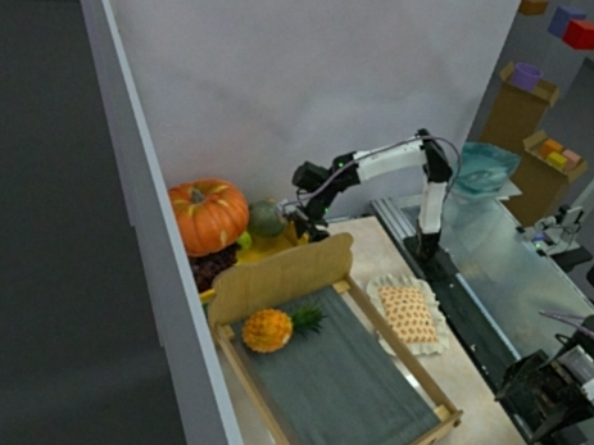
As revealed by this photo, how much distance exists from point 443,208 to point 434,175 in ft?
1.789

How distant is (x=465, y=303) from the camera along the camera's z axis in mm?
1339

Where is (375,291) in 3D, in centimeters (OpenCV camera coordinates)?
(23.0, 19.9, 131.7)

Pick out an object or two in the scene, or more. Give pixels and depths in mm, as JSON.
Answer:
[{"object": "wooden pet bed", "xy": [330, 412], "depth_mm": 992}, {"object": "orange pineapple", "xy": [271, 335], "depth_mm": 1037}]

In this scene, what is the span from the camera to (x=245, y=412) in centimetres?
106.4

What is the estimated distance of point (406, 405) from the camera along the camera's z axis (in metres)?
1.006

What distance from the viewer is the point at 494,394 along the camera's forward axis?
1.136 meters

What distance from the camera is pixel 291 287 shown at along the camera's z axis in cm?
118.2

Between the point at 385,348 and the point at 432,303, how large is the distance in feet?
0.750

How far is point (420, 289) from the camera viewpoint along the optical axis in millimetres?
1356

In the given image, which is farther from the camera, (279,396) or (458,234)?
(458,234)

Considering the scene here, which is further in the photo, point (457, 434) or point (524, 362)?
point (457, 434)

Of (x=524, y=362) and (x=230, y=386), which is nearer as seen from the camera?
(x=524, y=362)

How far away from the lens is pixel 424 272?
1.416 metres

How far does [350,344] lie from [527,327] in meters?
0.593

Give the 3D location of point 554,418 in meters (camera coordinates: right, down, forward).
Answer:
(0.448, 0.342, 0.711)

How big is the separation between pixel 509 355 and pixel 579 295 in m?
0.434

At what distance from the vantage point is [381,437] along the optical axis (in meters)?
0.946
